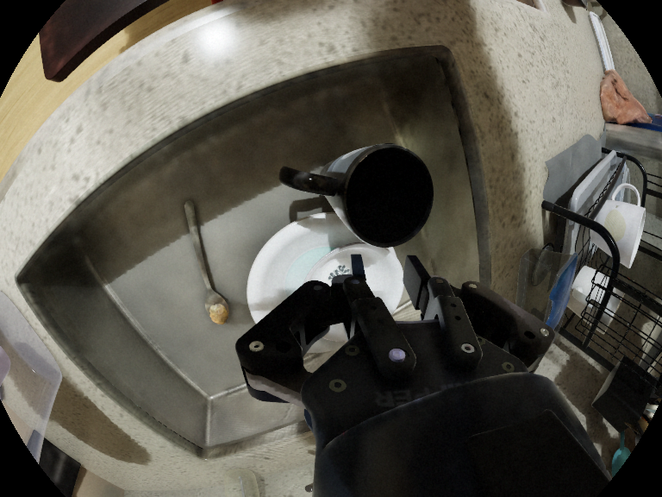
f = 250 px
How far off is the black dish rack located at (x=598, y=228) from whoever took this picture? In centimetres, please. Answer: Roughly 19.1 centimeters from the viewpoint.
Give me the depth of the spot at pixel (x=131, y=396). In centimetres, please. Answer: It's roughly 22.8 centimeters from the lens.
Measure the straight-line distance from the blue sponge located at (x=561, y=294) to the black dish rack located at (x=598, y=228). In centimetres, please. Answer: I'd say 10.5 centimeters.
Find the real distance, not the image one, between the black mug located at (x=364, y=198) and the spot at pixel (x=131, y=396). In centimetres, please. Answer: About 43.0 centimeters, straight-line.
